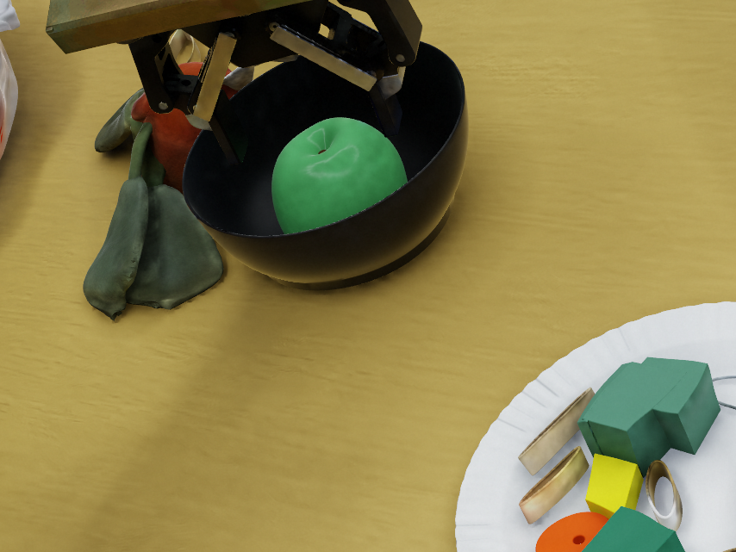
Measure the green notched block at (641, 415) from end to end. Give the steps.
Real span ~ 6.3 cm
Edges: (586, 441), (712, 384)
Span in pixels = sqrt((712 - 586)**2 + (441 - 384)**2) = 138 px
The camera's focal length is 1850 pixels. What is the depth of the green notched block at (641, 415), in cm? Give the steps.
Depth = focal length * real span / span in pixels = 1850 * 6.3 / 138 = 84.5 cm
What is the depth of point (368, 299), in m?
1.03
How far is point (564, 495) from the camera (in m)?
0.87
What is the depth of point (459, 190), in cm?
106.6
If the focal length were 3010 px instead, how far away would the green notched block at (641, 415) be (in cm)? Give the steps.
Depth = focal length * real span / span in pixels = 3010 * 6.3 / 138 = 137.4 cm
